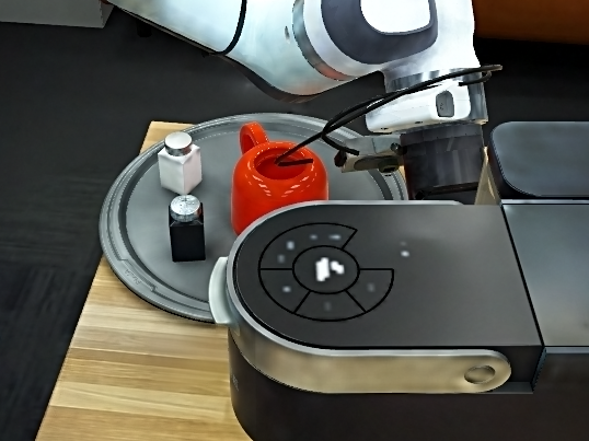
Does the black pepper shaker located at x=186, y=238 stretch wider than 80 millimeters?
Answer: no
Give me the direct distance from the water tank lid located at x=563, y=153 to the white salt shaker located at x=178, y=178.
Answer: ~505 millimeters
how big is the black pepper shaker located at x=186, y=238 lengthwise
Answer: ~73 millimeters
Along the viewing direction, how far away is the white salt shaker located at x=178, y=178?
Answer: ~977 millimeters
